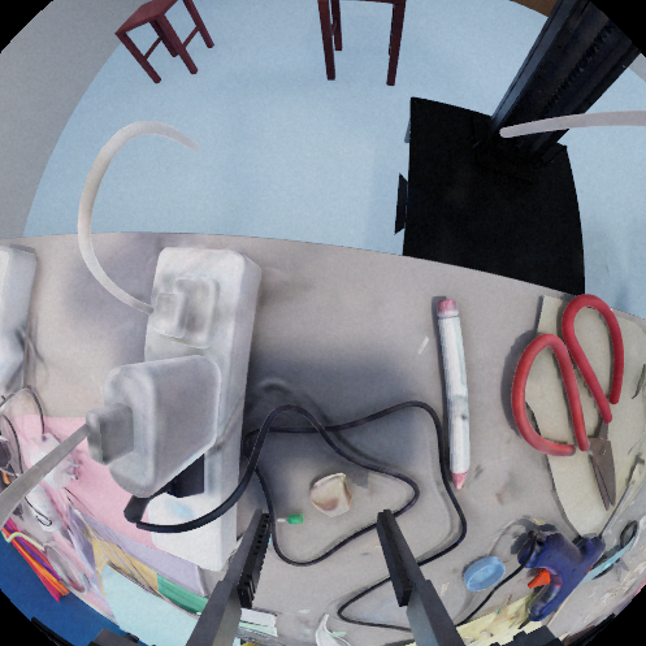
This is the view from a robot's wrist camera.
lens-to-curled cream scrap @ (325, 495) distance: 143 mm
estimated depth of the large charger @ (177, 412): 89 mm
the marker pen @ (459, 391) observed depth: 138 mm
